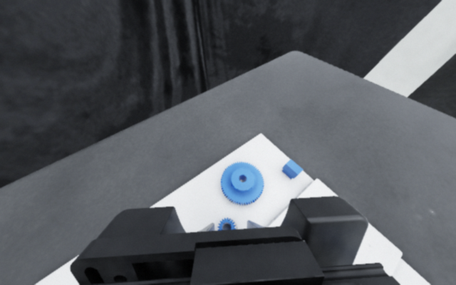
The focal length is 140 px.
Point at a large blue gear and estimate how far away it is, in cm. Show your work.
Pixel: (233, 190)
Opposite edges: (235, 162), (249, 204)
Apparent size = sqrt((249 - 235)**2 + (204 - 162)**2) = 44 px
Actual size ~ 6.2 cm
Depth = focal length * actual size / apparent size = 140 * 6.2 / 44 = 19.7 cm
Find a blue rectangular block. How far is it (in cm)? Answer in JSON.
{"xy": [293, 172], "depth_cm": 19.2}
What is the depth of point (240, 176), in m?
0.196
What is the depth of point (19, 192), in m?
0.210
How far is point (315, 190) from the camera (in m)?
0.189
